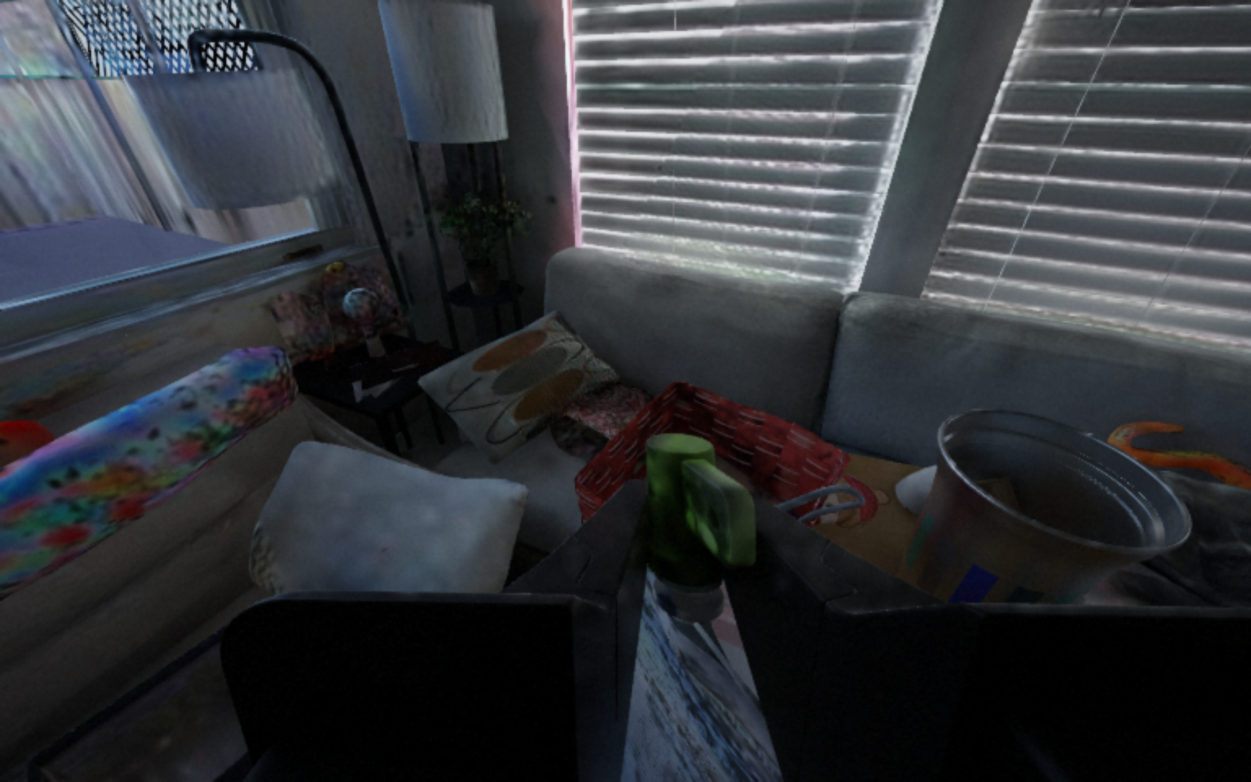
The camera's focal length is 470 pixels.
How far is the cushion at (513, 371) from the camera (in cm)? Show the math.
Actual size ≈ 26.1 cm
Edges: (493, 342), (549, 425)
Apparent size = √((549 - 493)² + (425 - 342)²) = 100 px
Depth = focal length · actual size / apparent size = 470 · 26.1 / 100 = 122.7 cm
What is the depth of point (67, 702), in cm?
82.7
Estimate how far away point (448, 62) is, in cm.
114.2
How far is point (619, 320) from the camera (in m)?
1.38
